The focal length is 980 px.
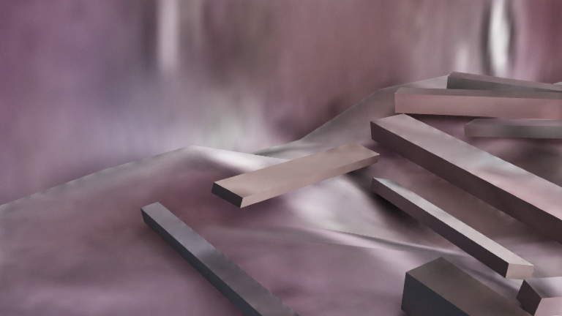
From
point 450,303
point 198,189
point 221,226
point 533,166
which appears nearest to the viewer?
point 450,303

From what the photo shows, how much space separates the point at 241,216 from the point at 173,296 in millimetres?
77

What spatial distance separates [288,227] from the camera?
348 millimetres

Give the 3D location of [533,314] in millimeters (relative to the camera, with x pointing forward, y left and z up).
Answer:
(274, -70, -44)

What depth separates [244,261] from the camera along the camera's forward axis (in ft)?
0.968

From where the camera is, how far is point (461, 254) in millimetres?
320

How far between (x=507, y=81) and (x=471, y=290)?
273 millimetres

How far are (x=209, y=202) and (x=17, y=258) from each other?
71 millimetres

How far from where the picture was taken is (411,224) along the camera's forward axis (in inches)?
14.88

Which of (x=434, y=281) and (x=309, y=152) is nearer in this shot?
(x=434, y=281)

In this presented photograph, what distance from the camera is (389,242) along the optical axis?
335 mm

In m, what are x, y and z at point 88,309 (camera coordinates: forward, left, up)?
(0.301, 0.059, -0.046)

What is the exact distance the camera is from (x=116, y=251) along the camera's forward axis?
33.5 centimetres

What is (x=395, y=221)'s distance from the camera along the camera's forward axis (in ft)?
1.238

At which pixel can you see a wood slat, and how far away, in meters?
(215, 272), 0.276 meters

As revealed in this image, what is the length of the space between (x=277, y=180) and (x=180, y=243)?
0.069 m

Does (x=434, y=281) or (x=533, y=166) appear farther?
(x=533, y=166)

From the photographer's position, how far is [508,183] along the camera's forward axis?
36.9cm
